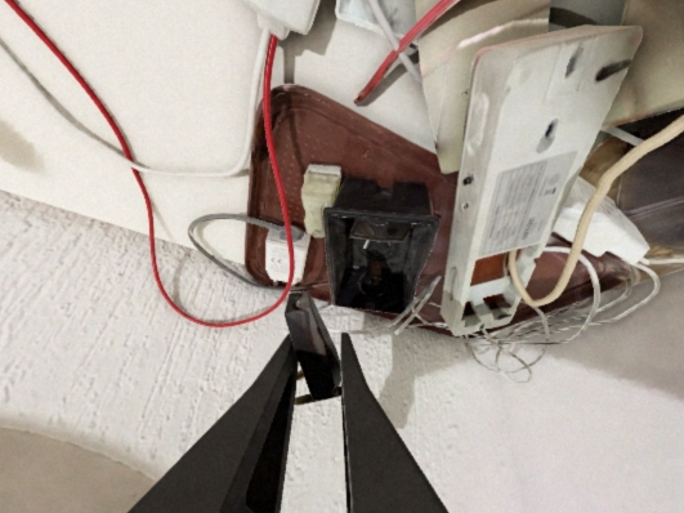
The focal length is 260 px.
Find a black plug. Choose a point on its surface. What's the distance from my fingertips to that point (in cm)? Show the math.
Where the fingertips would meet: pixel (318, 343), depth ≈ 11.8 cm
Black plug: pixel (304, 339), depth ≈ 10.0 cm
Forward = object depth - fingertip depth = 10.0 - 11.8 = -1.8 cm
Right of the fingertips ≈ -0.4 cm
Down from the fingertips ≈ -0.4 cm
Total distance = √(forward² + right² + down²) = √((-1.8)² + (-0.4)² + (-0.4)²) = 1.9 cm
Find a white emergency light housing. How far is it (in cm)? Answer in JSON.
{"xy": [570, 97], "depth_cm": 9.5}
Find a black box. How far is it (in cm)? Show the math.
Location: (393, 204)
Opposite edges: (324, 241), (431, 250)
Size in the image = √((431 - 324)² + (250 - 241)²) = 107 px
Physical size ≈ 6.6 cm
Distance from the camera = focal length × physical size / size in the image = 260 × 6.6 / 107 = 16.0 cm
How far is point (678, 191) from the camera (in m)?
0.140
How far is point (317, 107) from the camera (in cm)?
14.1
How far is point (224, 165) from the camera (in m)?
0.179
